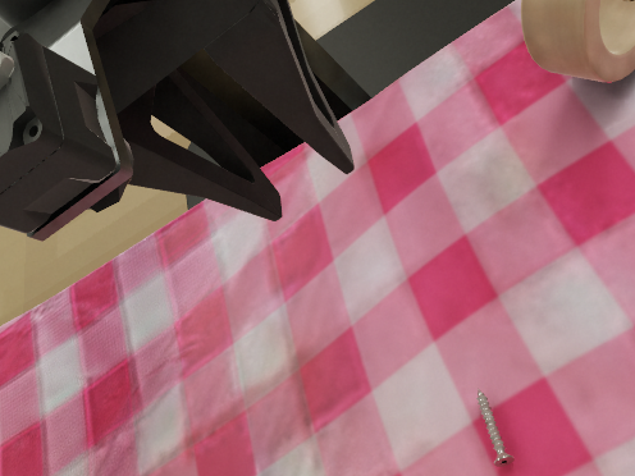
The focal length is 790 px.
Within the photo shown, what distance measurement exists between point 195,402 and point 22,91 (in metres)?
0.231

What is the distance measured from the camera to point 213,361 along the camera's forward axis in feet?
1.139

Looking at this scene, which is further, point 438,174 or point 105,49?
point 438,174

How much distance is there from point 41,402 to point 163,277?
9.1 centimetres

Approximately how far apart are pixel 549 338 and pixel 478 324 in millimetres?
27

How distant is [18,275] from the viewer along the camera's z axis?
190.1 centimetres

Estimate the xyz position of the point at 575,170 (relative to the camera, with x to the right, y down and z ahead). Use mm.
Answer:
(93, -24, 284)

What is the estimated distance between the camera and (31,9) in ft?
0.649

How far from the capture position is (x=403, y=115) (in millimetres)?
340

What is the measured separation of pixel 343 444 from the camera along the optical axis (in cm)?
29.4

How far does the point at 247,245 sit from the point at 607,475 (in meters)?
0.186

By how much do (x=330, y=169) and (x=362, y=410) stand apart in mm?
111

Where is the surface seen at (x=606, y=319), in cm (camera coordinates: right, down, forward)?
(9.4, 2.6, 25.5)

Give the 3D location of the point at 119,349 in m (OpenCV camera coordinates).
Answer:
(-0.094, 0.053, 0.384)

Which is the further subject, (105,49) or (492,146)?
(492,146)

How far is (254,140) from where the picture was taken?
2.938 feet

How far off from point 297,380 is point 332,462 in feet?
0.123

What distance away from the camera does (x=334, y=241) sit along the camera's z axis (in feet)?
1.100

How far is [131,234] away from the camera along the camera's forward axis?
5.636ft

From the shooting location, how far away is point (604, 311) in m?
0.257
